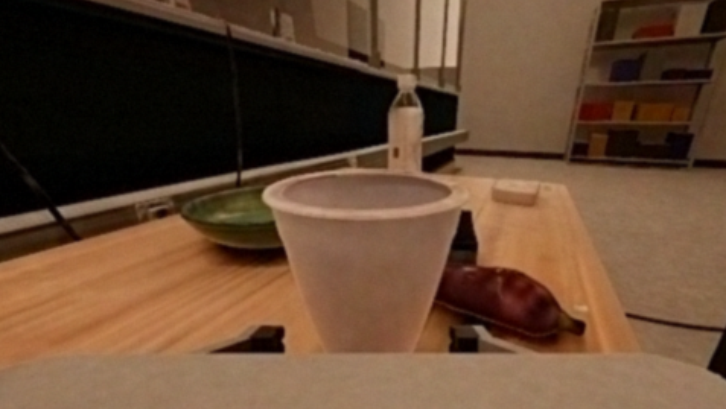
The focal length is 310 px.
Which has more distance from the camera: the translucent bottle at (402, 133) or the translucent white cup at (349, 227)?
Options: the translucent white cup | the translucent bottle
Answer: the translucent bottle
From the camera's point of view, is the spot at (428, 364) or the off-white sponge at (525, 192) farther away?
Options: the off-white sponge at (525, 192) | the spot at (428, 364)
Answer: the off-white sponge at (525, 192)
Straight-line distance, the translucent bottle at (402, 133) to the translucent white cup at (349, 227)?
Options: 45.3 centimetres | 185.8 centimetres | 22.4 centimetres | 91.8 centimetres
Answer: 45.3 centimetres
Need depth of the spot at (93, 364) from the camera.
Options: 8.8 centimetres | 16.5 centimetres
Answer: 8.8 centimetres
